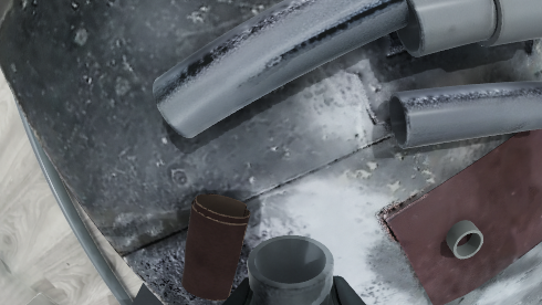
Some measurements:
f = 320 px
Query: How far away does the grey coupling near 456,9 sit from the point where this was shot in centimeters? Reply in plain English.
Result: Roughly 10.0cm.
Query: narrower than 2.1cm, the rolled brown sandpaper near 225,234?
Result: no
